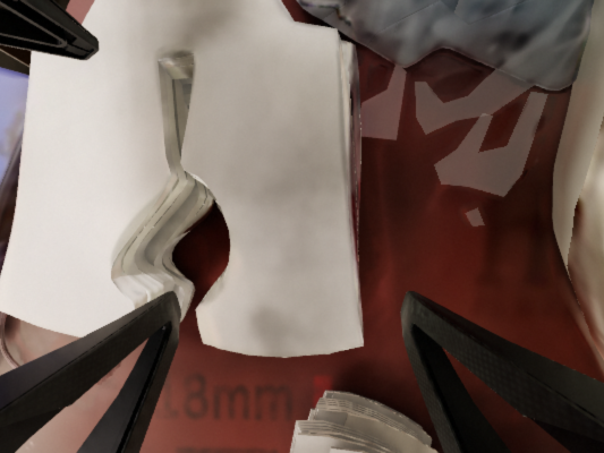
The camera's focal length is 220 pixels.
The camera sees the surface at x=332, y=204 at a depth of 5.2 inches.
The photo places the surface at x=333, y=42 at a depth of 5.1 inches.
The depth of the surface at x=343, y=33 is 7.0 inches.
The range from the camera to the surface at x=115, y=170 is 4.8 inches.
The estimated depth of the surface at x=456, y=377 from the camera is 3.2 inches.
